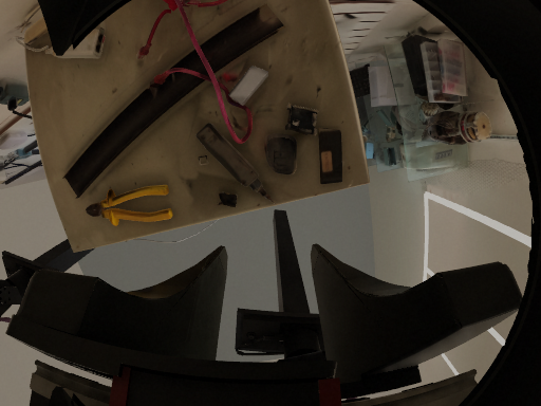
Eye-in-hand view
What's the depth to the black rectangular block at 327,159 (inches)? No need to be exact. 14
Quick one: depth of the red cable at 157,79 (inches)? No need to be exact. 12
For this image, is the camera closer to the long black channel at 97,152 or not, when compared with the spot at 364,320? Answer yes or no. No.
